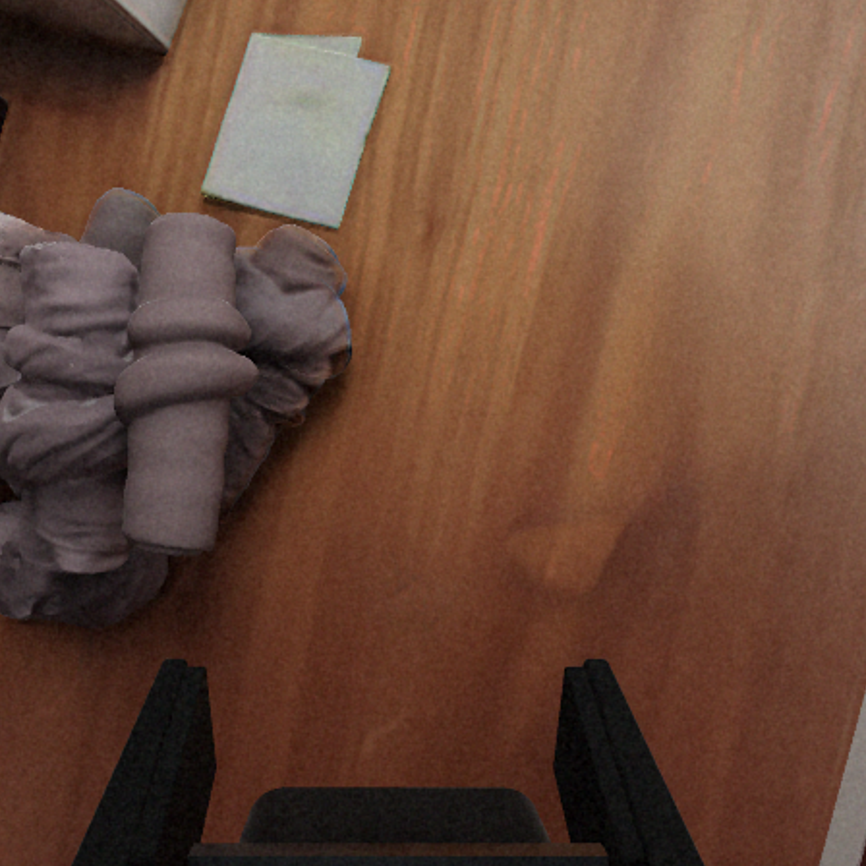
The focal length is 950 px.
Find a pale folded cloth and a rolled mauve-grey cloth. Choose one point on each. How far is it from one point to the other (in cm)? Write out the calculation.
Pale folded cloth: at (298, 144), depth ≈ 37.7 cm
Rolled mauve-grey cloth: at (165, 466), depth ≈ 30.5 cm
Gap in the image plane ≈ 13.8 cm
Depth gap = 37.7 - 30.5 = 7.2 cm
Distance = √(gap in the image plane² + depth gap²) = √(13.8² + 7.2²) = 15.6 cm
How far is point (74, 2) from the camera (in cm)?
38.5
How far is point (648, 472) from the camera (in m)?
0.32
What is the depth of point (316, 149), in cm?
37.4
